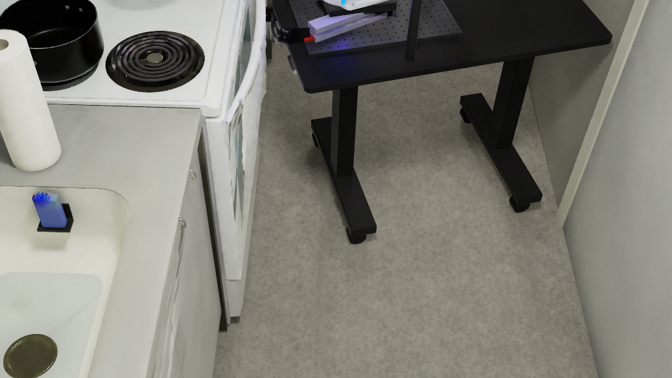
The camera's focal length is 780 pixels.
From where the camera stands, is the blue sponge at (x=56, y=218) or point (x=531, y=283) closer? Answer: blue sponge at (x=56, y=218)
Depth comparison between point (x=231, y=113) and point (x=291, y=4): which is farther? Answer: point (x=291, y=4)
In terms of distance to the camera, which is greater: point (x=648, y=222) or point (x=567, y=299)? Answer: point (x=567, y=299)
Roughly how far is the blue sponge at (x=56, y=218) from point (x=648, y=222) in the actual scene? (in meters) No need to be exact. Digits only. Answer: 1.5
